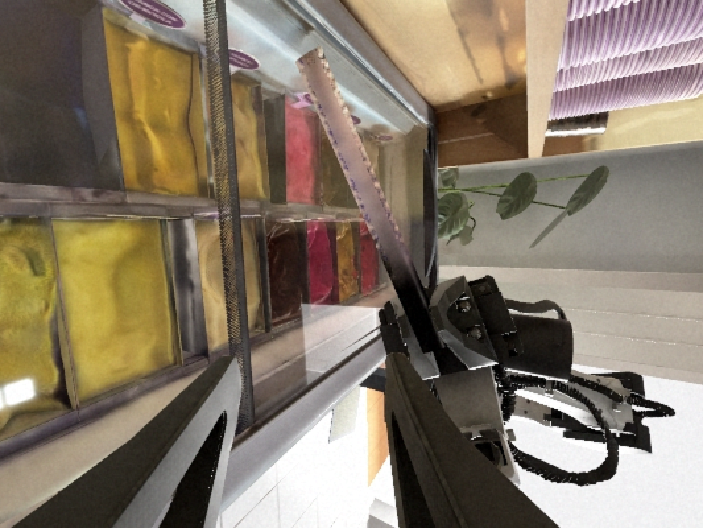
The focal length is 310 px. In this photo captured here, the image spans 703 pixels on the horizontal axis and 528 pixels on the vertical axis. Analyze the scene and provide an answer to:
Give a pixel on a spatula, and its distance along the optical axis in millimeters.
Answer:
(397, 255), 189 millimeters

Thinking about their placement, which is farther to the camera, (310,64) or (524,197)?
(524,197)

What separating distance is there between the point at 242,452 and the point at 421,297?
0.273 metres

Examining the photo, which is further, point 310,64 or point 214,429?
point 310,64

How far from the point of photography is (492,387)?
0.798ft

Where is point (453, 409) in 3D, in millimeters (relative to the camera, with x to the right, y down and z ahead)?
(77, 112, 245)

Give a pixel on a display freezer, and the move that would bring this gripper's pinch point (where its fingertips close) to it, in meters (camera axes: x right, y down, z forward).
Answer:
[281,427], offset (-0.076, 0.169, 0.287)

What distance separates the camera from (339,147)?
18.0 cm

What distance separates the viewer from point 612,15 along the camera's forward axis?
1.218 feet

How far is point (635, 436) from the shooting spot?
394 mm

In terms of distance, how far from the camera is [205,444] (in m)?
0.079

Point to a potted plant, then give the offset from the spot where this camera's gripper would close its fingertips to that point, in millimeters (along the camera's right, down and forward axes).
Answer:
[519,189], offset (883, -427, 1594)

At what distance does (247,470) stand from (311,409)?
4.71 inches

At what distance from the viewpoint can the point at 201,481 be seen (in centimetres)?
7.4

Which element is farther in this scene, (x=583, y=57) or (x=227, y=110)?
(x=583, y=57)

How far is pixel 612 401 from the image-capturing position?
402 millimetres

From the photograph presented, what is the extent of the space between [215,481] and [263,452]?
0.328 m

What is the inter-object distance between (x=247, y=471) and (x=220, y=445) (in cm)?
32.0

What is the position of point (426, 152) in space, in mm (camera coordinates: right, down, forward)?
(221, -336, 946)

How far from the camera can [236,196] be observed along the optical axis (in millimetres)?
328
